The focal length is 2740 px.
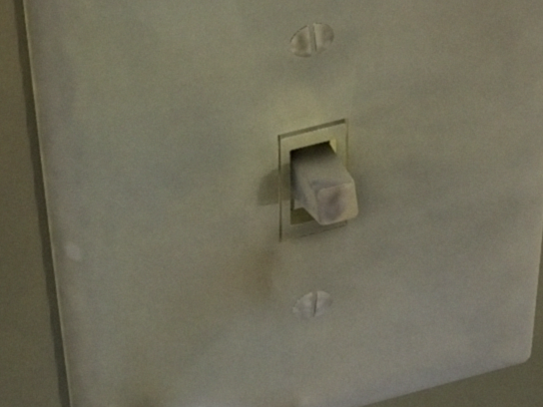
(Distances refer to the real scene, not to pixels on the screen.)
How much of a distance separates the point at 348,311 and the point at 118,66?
3.10 inches

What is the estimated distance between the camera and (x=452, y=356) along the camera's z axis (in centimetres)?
45.6

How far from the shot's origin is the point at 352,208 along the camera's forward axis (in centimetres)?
40.0

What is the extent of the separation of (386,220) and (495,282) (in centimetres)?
2.9

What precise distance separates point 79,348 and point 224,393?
3.0cm

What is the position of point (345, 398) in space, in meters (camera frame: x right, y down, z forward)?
(0.012, 0.032, 0.456)

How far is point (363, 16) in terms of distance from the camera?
0.390 metres

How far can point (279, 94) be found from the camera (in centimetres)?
39.6

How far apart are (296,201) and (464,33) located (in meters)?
0.038

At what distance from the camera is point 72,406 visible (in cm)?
44.1

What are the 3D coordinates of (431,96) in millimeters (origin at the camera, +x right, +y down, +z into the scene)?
(24, -16, 406)

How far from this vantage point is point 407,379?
457 millimetres

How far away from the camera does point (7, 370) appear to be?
0.433m

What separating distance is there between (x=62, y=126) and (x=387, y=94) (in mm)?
50

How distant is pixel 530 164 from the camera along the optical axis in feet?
1.393

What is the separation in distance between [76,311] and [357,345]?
0.052 metres

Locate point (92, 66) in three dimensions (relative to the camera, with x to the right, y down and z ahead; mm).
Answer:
(-25, -19, 378)

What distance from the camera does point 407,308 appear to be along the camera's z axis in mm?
444
